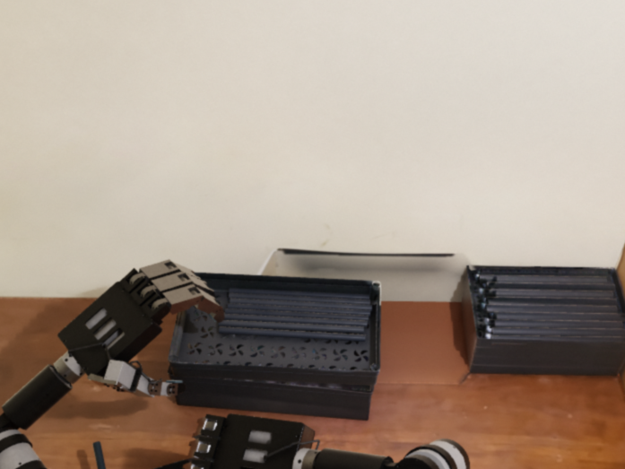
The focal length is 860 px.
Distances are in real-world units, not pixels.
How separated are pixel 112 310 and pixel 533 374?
2.540 ft

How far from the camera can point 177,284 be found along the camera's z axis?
132.3 centimetres

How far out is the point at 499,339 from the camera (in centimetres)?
149.2

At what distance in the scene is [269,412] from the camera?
59.57 inches

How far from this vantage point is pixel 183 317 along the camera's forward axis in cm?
151.6

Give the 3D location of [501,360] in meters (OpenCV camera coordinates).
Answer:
(0.346, 0.231, 1.541)

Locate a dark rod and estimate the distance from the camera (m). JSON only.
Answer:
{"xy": [338, 337], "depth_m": 1.493}

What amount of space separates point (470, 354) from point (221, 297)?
0.471 meters

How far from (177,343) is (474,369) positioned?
1.775ft

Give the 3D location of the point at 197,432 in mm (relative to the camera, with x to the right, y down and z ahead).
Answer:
(-159, 276, 1195)

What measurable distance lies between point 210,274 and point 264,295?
4.05 inches

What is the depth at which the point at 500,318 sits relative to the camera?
1536mm

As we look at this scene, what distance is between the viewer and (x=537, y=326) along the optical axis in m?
1.523

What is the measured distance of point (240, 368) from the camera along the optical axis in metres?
1.415

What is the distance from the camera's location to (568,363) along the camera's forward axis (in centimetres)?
154.2

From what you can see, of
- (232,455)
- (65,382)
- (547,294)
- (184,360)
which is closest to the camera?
(232,455)

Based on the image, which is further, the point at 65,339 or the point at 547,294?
the point at 547,294

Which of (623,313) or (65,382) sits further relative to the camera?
(623,313)
